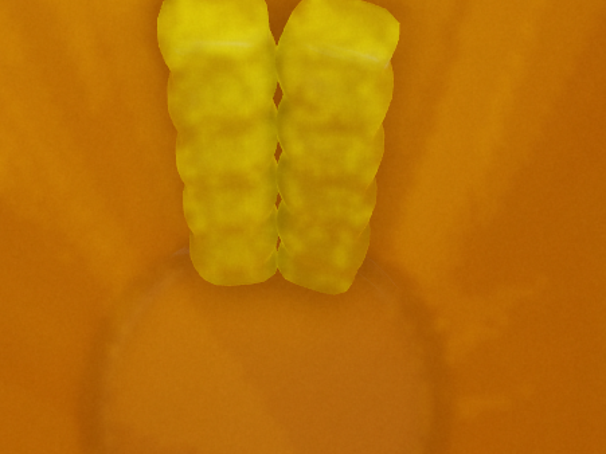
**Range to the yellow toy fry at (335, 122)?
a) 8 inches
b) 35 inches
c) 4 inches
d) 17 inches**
c

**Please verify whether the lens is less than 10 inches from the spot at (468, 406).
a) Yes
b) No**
a

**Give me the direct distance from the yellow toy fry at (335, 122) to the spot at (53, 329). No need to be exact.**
2 inches

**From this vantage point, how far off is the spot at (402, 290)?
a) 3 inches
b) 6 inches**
b

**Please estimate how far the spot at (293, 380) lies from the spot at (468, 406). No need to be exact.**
1 inch

